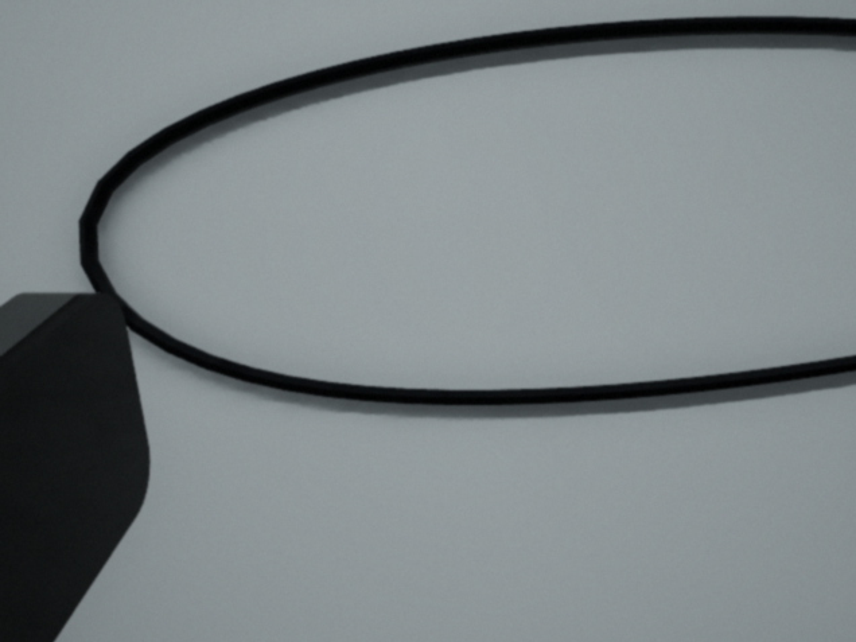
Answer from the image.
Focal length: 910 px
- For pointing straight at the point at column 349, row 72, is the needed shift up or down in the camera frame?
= up
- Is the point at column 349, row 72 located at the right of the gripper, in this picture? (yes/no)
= No
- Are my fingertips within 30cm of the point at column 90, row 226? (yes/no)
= Yes
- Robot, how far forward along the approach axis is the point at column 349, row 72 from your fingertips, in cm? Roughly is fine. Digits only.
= 11
